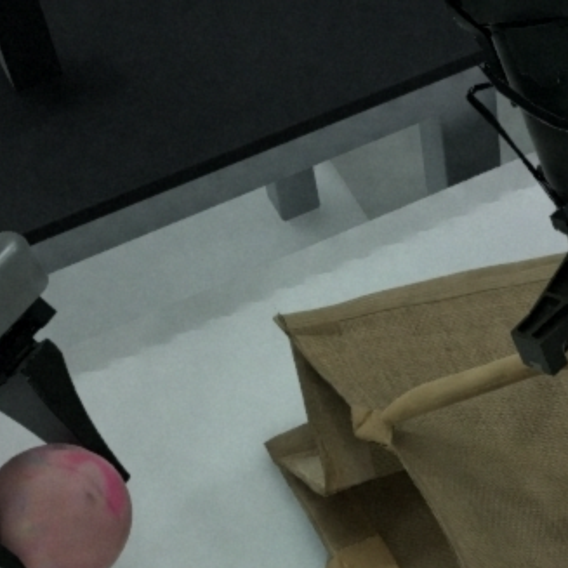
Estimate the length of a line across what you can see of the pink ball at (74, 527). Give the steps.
True size ≈ 6.5 cm
Edge pixels: (13, 456), (109, 567)
Size in pixels = √((109 − 13)² + (567 − 456)²) = 147 px
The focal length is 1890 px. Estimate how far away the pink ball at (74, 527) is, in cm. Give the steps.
Depth = focal length × true size / size in pixels = 1890 × 6.5 / 147 = 83.6 cm
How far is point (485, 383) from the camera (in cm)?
88.9
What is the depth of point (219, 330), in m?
1.10
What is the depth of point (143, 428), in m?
1.06
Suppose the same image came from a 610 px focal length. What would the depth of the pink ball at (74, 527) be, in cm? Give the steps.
Depth = focal length × true size / size in pixels = 610 × 6.5 / 147 = 27.0 cm
